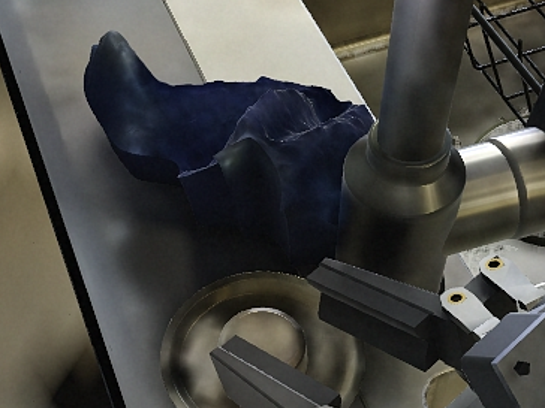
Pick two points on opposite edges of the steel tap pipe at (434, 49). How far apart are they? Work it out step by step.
Real span ≈ 2.2 cm
Endpoints: (389, 43), (462, 53)
Apparent span = √((462 - 389)² + (53 - 43)²) = 74 px
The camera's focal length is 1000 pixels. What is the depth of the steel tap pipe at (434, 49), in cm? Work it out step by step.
Depth = focal length · real span / apparent span = 1000 · 2.2 / 74 = 29.7 cm
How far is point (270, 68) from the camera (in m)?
0.499
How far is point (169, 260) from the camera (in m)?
0.436
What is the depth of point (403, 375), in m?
0.396
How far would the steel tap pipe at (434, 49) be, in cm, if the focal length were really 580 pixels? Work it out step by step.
Depth = focal length · real span / apparent span = 580 · 2.2 / 74 = 17.2 cm
